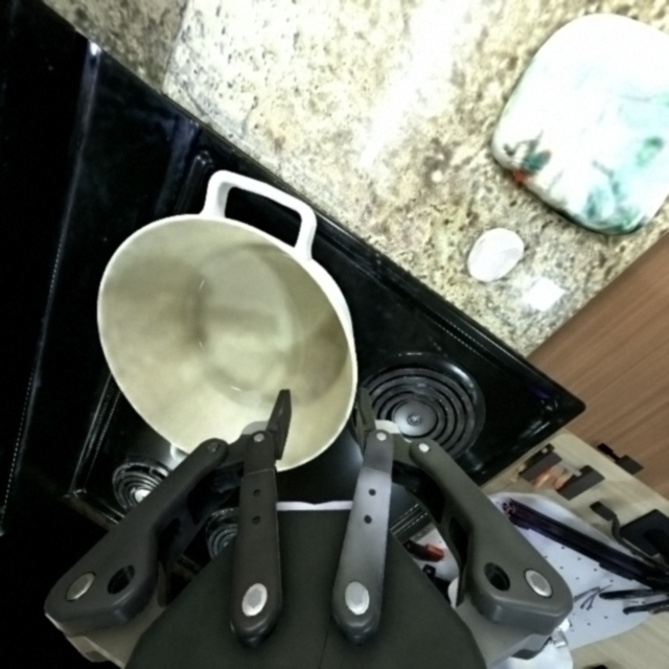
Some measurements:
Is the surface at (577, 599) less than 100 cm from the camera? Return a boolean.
True
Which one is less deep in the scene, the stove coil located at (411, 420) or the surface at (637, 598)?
The stove coil located at (411, 420)
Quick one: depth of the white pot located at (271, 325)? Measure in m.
Approx. 0.300 m
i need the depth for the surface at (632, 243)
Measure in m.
Approx. 0.273 m
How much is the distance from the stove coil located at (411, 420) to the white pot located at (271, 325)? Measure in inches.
Approx. 8.9 in
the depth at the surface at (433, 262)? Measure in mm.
Approx. 313 mm
